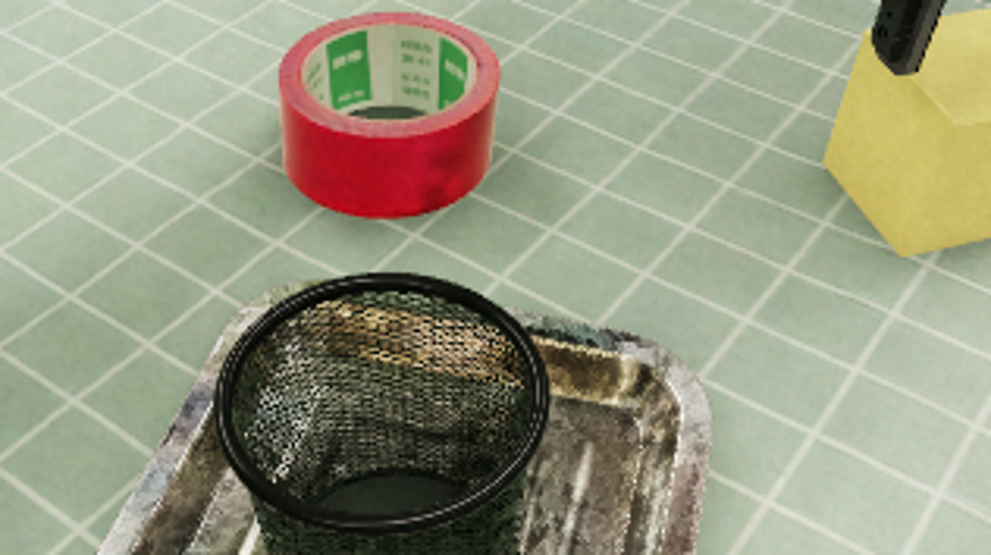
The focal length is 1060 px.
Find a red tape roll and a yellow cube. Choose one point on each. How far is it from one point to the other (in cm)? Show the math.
Red tape roll: pixel (453, 139), depth ≈ 45.7 cm
Yellow cube: pixel (892, 136), depth ≈ 44.7 cm
Difference across the image ≈ 18.5 cm
Depth difference = 45.7 − 44.7 = 1.0 cm
Total distance = √(difference across the image² + depth difference²) = √(18.5² + 1.0²) = 18.5 cm
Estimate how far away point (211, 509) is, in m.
0.377
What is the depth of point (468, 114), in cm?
45.6
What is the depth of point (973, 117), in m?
0.409
